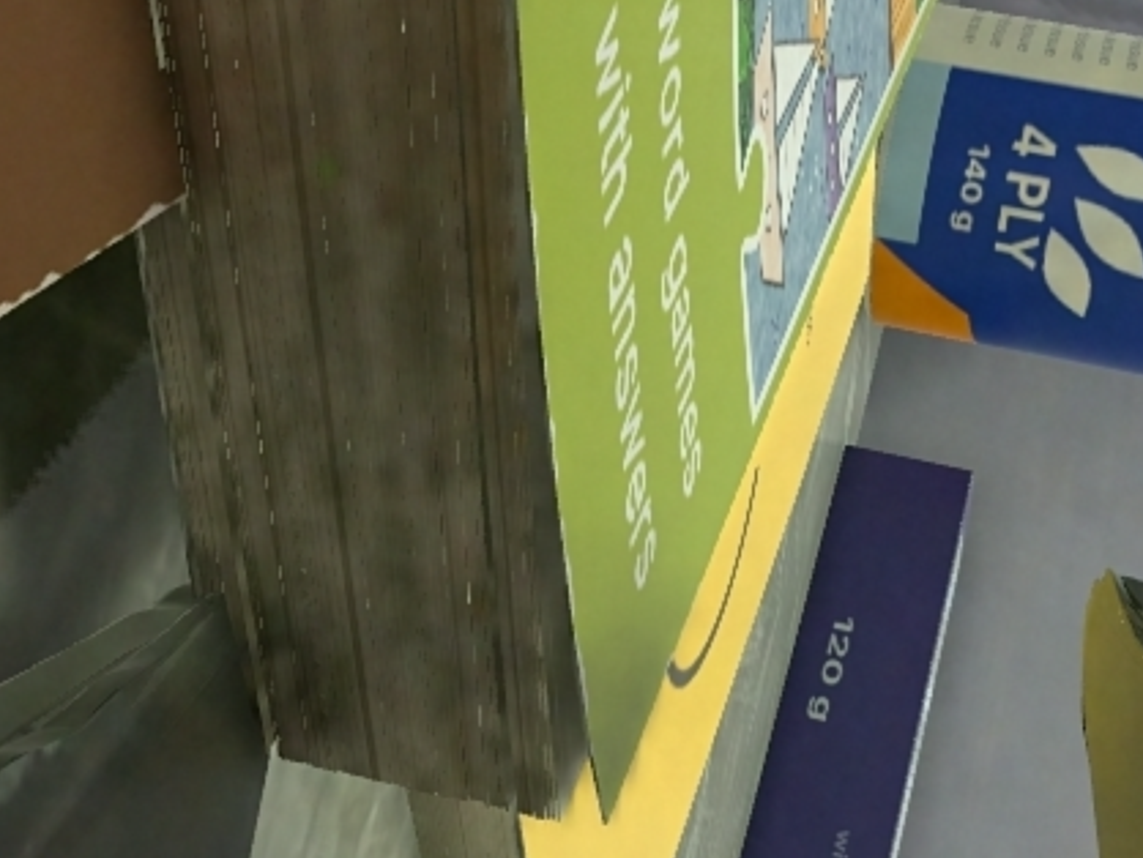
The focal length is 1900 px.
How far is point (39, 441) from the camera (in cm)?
13.6
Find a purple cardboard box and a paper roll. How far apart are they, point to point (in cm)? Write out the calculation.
Purple cardboard box: at (827, 755), depth ≈ 56.8 cm
Paper roll: at (1125, 200), depth ≈ 55.3 cm
Difference in the image plane ≈ 18.7 cm
Depth difference = 56.8 - 55.3 = 1.5 cm
Straight-line distance = sqrt(difference in the image plane^2 + depth difference^2) = sqrt(18.7^2 + 1.5^2) = 18.8 cm
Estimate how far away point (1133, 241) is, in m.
0.554
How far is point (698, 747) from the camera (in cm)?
34.8
